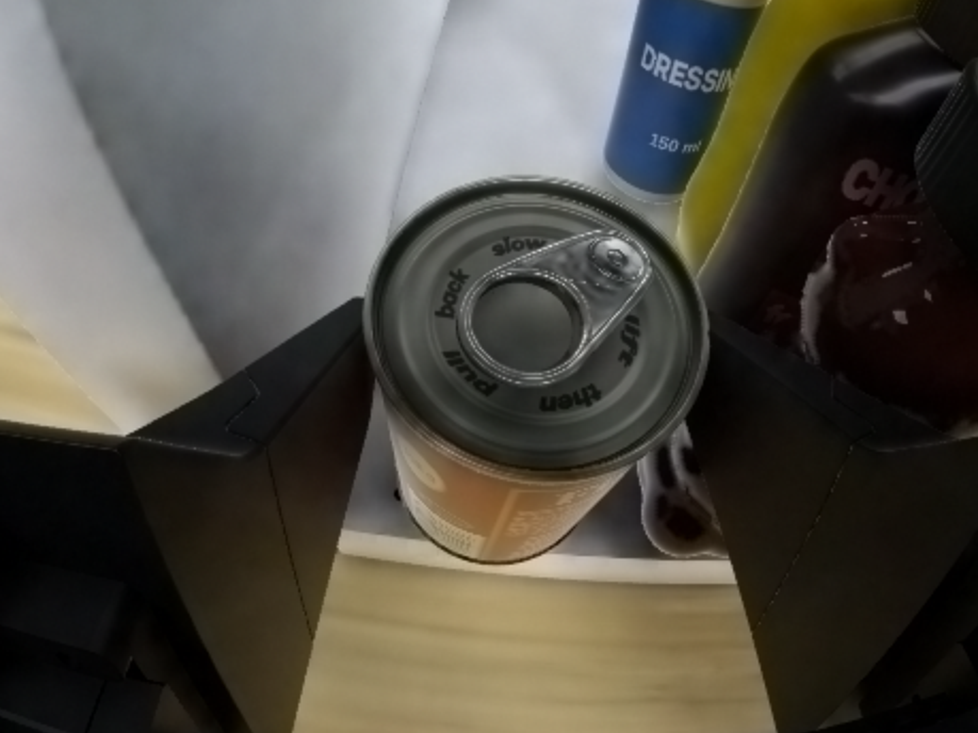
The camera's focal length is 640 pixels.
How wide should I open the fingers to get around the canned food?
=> Roughly 0.065 m.
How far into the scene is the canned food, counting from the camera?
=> Roughly 0.097 m.
